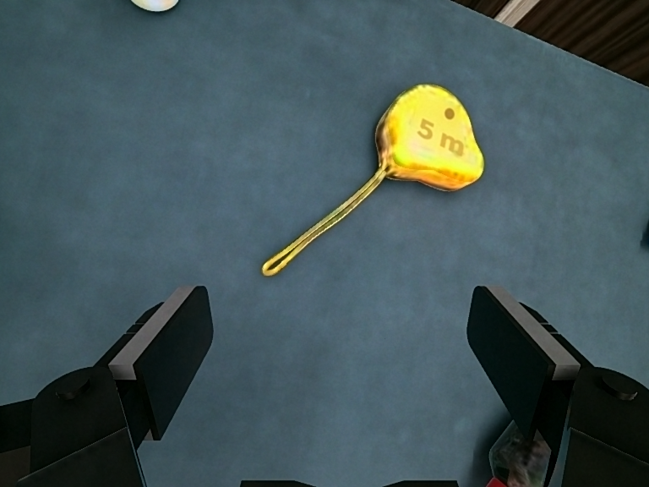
<question>Is the yellow case at column 422, row 134 less than 0.14 metres out from the lens? (Y/N)</question>
<answer>N</answer>
<question>So how far away from us is the point at column 51, row 47 in this picture in meters?</question>
<answer>0.217</answer>
<question>Camera distance of the point at column 174, row 442 in meters?</question>
<answer>0.202</answer>
<question>How far is the point at column 592, row 75 from where the picture was taken in meters?</question>
<answer>0.320</answer>
